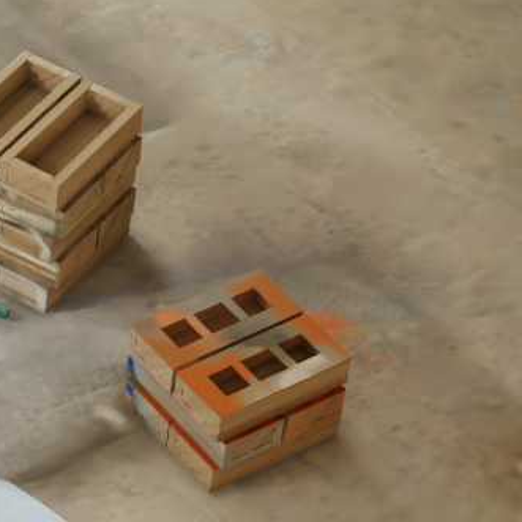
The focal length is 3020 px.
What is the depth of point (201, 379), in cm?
328.3
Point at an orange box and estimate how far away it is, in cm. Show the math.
Position in the image: (246, 399)
Edge pixels: (187, 412), (336, 342)
Span in the image = sqrt((336 - 187)^2 + (412 - 342)^2) = 165 px
True span ≈ 18.8 cm
Depth = focal length * true span / span in the image = 3020 * 18.8 / 165 = 344.1 cm
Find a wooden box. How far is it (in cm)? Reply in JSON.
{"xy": [90, 196], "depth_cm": 345.8}
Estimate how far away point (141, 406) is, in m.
3.39
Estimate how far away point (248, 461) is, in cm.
332.7
